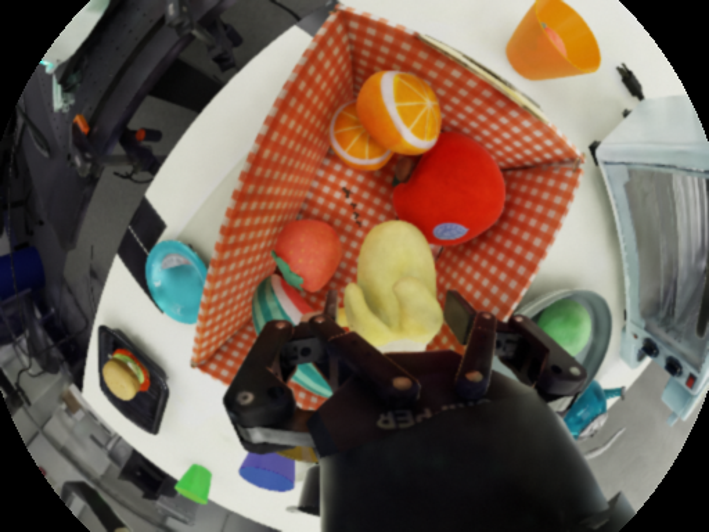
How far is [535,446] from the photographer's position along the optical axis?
0.030 m

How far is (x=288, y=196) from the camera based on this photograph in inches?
7.07

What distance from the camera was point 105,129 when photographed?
0.568 ft

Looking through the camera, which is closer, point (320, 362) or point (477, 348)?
point (477, 348)

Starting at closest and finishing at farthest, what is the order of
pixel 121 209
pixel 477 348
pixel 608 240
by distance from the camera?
1. pixel 477 348
2. pixel 608 240
3. pixel 121 209

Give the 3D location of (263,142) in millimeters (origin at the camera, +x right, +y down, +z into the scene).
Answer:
(-46, -63, 116)

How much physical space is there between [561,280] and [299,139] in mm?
314

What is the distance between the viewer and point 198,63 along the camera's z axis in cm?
77.0

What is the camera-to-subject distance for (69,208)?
7.85 inches

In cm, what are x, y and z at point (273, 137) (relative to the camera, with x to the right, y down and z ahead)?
(-4.3, -6.8, 12.2)

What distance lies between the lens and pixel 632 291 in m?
0.199

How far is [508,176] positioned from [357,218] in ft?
0.430

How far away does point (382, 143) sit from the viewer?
140 millimetres

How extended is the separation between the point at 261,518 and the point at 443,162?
0.987 metres

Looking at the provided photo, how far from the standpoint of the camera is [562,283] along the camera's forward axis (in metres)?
0.243

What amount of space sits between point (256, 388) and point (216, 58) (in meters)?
0.338

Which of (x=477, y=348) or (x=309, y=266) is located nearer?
(x=477, y=348)
